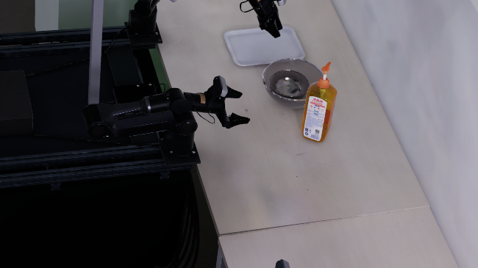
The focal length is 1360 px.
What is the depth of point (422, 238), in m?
4.263
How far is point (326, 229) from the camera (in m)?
4.230
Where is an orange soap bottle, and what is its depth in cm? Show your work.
Position in the image: (323, 101)
Opposite edges: (306, 98), (335, 104)
Size in the image = √((335 − 306)² + (104 − 98)²) = 30 px
True size ≈ 9.8 cm
Depth = focal length × true size / size in the image = 1360 × 9.8 / 30 = 444.3 cm
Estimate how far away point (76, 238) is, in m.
4.376
